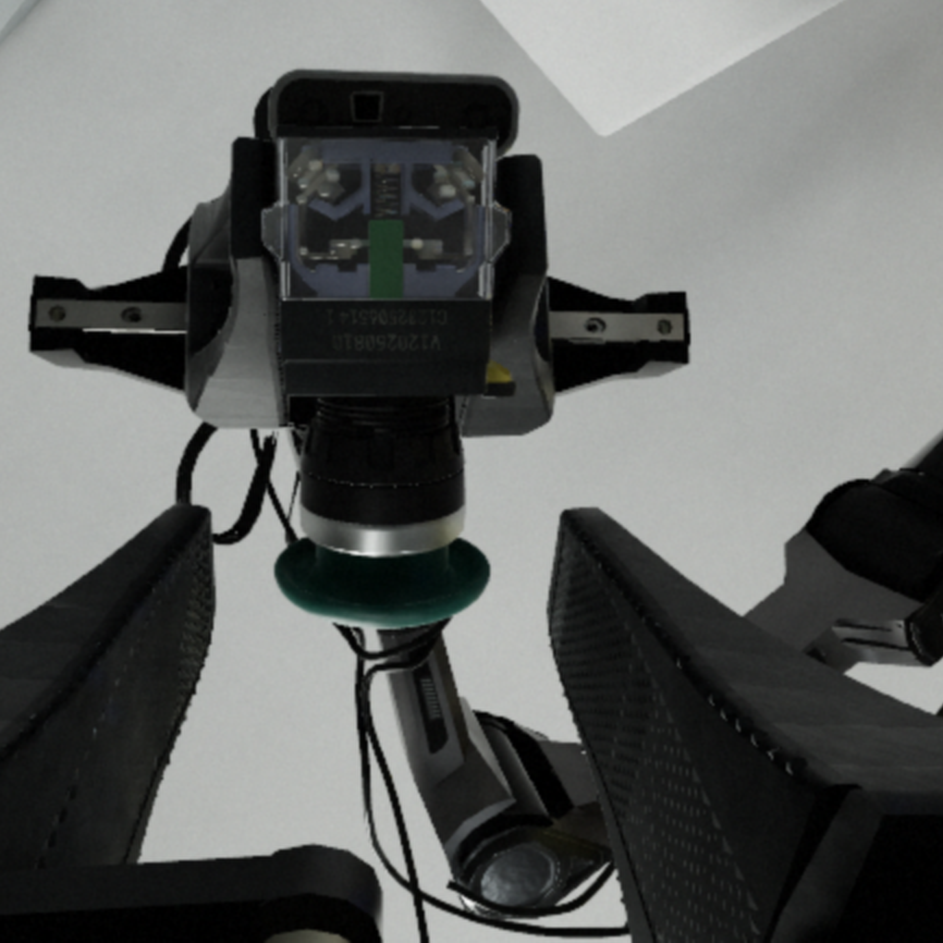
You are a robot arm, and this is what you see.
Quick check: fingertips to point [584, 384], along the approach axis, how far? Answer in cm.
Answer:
around 8.4 cm
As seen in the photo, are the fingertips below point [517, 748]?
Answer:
no
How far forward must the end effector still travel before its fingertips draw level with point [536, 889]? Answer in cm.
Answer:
around 16.1 cm
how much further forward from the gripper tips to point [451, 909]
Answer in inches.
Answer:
around 7.0 in
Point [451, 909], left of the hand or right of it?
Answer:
right
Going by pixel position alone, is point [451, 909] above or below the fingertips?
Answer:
below
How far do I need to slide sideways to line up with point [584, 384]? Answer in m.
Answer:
0.053 m right
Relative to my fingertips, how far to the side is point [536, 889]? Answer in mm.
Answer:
80 mm right
